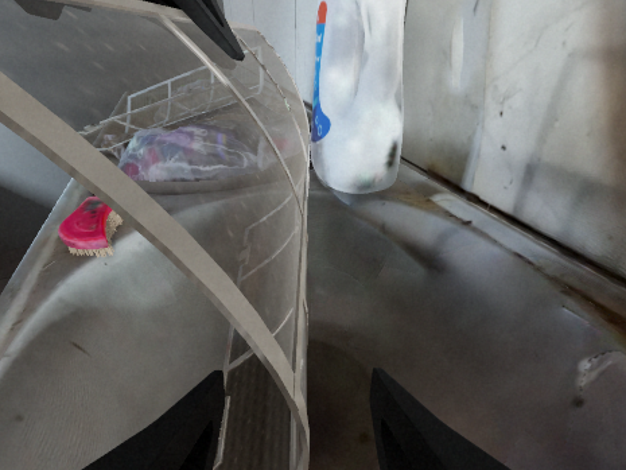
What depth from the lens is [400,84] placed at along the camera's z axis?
1.229ft

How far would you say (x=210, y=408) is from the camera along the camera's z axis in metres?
0.088

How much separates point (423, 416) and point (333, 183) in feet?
1.220

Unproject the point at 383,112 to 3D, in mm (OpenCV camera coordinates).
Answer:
(80, -140, 373)

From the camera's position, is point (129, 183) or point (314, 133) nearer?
point (129, 183)

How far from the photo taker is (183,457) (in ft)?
0.229

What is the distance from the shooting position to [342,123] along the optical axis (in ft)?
1.302

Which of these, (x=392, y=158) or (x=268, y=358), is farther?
(x=392, y=158)

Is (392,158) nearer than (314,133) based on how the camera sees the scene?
Yes

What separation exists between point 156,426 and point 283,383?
3.0 cm

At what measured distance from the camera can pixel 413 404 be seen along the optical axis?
3.05 inches

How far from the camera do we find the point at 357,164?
1.304ft

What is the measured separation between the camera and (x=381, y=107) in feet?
1.217

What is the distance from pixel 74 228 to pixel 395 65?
386mm

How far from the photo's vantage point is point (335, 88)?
0.410 m

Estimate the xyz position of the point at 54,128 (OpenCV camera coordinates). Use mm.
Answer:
(-39, -16, 46)

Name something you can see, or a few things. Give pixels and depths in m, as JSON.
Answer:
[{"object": "filter", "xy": [240, 201], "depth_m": 0.086}, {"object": "red scrub brush", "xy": [89, 236], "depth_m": 0.308}]

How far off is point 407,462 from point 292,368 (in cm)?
4.2
